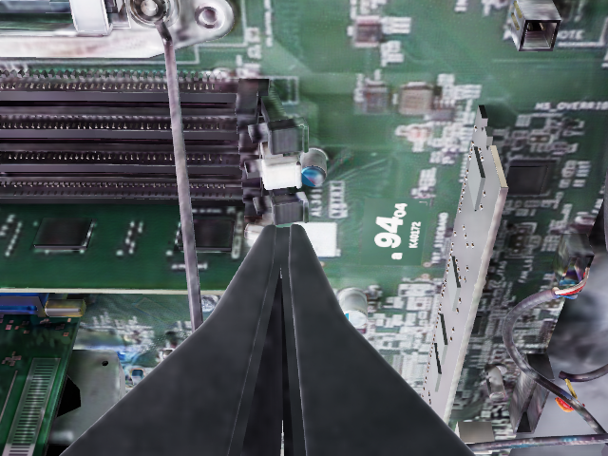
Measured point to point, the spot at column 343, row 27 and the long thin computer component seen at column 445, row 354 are 4 inches apart.
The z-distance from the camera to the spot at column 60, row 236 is 7 inches.
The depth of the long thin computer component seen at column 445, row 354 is 8 inches.
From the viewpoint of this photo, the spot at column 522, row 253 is 8 inches away.
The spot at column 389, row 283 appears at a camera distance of 8 inches.
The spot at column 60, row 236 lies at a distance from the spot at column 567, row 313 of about 6 inches.
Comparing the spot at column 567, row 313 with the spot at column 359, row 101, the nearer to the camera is the spot at column 359, row 101.
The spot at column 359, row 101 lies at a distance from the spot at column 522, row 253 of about 3 inches.
